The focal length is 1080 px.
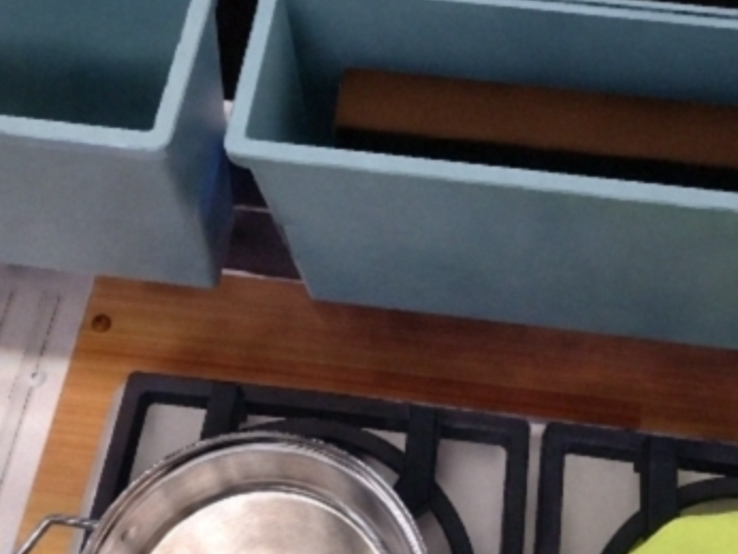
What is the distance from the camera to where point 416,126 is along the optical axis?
0.269 metres

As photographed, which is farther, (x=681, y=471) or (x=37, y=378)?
(x=37, y=378)

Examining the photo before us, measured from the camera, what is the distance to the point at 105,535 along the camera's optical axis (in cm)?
30.3

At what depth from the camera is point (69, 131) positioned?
23.7 cm

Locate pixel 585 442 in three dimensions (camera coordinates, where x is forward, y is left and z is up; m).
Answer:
(0.353, -0.070, -0.053)

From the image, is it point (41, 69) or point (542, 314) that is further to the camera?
point (542, 314)

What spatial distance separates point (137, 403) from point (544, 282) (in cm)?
14.5

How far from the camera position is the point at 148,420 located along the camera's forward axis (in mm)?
369

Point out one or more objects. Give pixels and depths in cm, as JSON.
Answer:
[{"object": "silver metal pot", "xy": [261, 542], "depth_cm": 32.8}]

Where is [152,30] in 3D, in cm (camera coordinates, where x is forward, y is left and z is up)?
(27.8, 5.7, 6.4)

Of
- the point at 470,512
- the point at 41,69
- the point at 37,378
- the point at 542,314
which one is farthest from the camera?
the point at 37,378

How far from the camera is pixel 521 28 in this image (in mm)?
258

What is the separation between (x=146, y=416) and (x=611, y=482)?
0.511 ft

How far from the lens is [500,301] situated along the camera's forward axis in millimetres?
323

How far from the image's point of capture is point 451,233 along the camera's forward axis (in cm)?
27.1

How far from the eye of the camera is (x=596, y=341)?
0.393 meters

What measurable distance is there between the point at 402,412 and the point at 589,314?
0.073m

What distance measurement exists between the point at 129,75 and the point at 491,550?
18.4 cm
